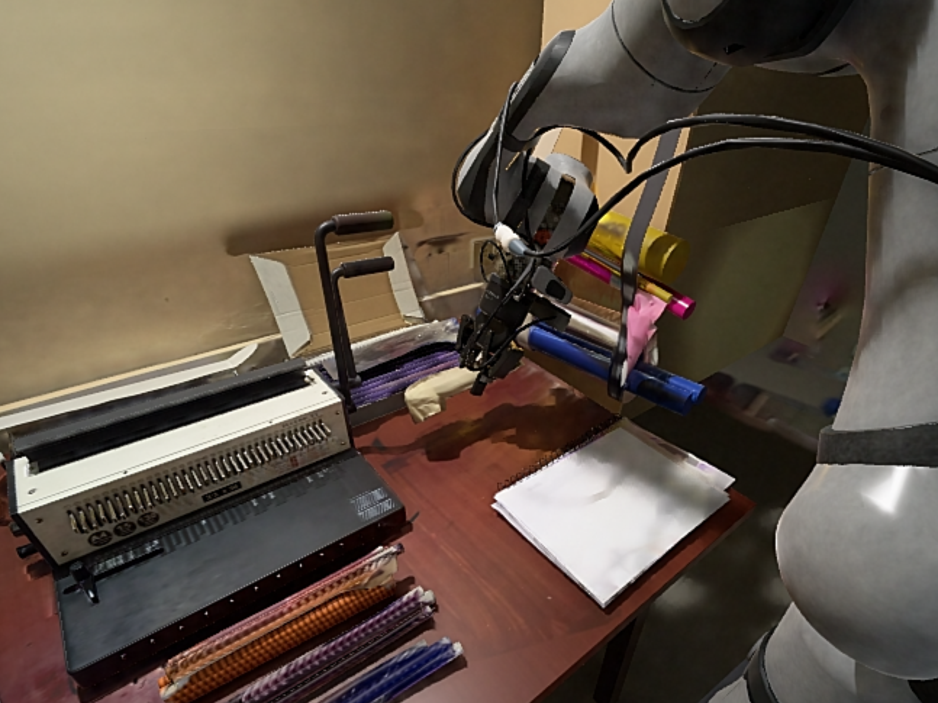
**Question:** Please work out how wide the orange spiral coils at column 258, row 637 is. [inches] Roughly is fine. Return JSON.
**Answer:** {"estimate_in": 2}

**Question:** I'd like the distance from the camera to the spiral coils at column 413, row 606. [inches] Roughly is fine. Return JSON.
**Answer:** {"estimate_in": 23}

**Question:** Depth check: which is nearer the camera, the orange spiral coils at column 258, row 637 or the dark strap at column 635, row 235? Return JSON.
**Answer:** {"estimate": "orange spiral coils"}

